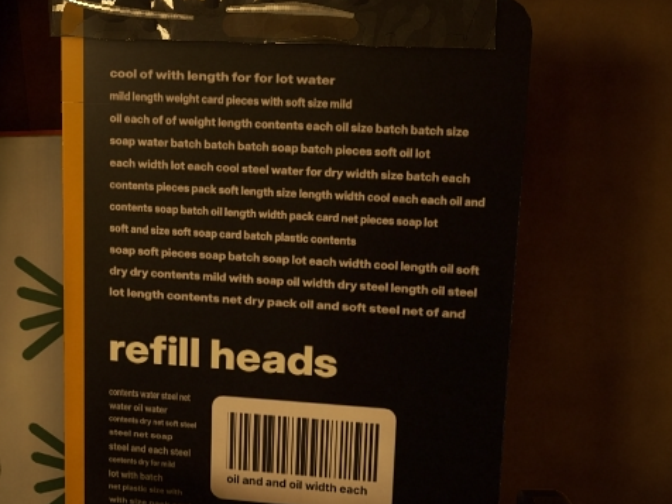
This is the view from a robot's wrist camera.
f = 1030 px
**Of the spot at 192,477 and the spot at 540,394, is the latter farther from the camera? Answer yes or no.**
yes

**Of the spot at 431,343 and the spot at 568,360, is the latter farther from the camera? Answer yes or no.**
yes

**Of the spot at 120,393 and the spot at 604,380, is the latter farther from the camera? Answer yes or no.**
yes

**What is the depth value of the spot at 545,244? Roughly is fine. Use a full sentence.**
In camera coordinates, the spot at 545,244 has a depth of 23cm.

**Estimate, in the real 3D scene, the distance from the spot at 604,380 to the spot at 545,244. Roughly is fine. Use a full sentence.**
In the real scene, the spot at 604,380 and the spot at 545,244 are separated by 3cm, point to point.

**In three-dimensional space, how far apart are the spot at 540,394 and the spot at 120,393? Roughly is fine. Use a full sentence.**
The spot at 540,394 and the spot at 120,393 are 10cm apart.

